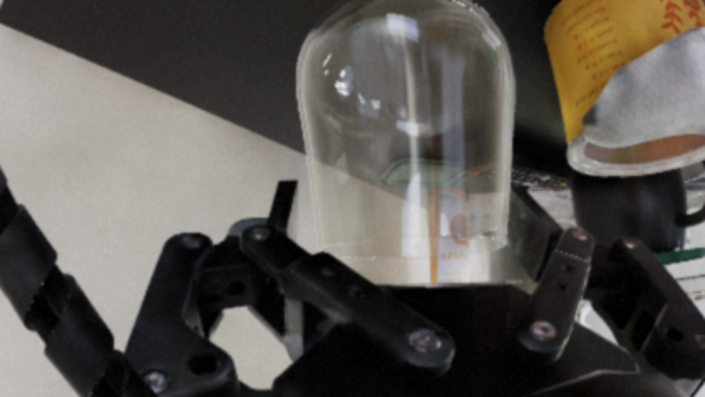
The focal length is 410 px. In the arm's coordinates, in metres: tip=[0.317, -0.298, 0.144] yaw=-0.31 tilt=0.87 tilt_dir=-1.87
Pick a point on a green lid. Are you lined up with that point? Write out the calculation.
Green lid: pixel (694, 252)
Going straight down, the gripper lands at: (392, 42)
Error right in the image ≈ 0.222 m
Error up in the image ≈ -0.035 m
Image right, in the arm's axes = (cos(yaw), sin(yaw)) = (cos(-0.31), sin(-0.31)) = (0.952, -0.305)
Image up, in the arm's axes = (-sin(yaw), cos(yaw)) = (0.305, 0.952)
Move = error right × image right + error up × image up = 0.222 × (0.952, -0.305) + (-0.035) × (0.305, 0.952) = (0.201, -0.101) m
New position = tip + move = (0.317, -0.298) + (0.201, -0.101) = (0.518, -0.399) m
Length of the move = √(0.201² + (-0.101)²) = 0.225 m
Lined up (within 0.02 m)? 0.225 ≥ 0.02, so no
